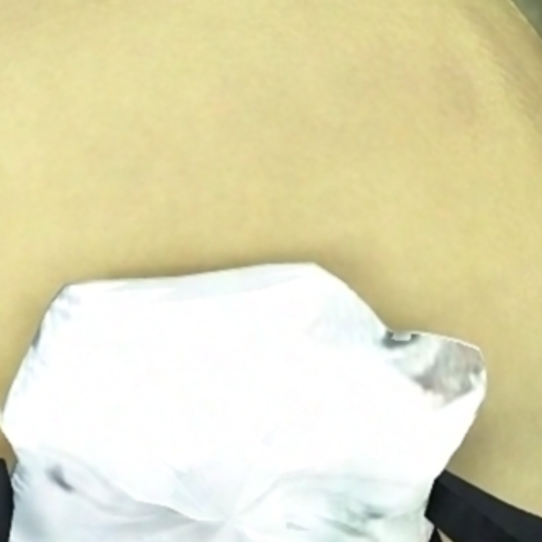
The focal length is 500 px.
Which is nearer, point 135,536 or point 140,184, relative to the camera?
point 135,536

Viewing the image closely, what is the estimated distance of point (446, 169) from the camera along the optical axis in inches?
5.19

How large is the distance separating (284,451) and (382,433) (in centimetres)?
1.8

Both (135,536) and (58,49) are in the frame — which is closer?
(135,536)

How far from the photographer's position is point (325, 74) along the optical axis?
5.08 inches

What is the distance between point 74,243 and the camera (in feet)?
0.375

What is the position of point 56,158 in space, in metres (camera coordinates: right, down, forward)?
(-0.053, -0.029, 0.115)

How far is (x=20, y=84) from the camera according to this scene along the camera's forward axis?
11.6cm

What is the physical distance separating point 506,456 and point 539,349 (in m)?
0.031

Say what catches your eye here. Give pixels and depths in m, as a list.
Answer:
- white rag (215, 410): 0.094 m

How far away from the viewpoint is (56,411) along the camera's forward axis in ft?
0.297

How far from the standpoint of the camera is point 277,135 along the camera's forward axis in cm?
12.5

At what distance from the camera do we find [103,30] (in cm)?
12.1

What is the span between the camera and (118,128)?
0.390 ft

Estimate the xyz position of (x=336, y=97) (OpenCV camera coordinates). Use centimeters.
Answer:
(1.9, -4.6, 12.9)

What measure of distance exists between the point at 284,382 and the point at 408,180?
67mm

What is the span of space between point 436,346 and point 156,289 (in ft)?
0.183
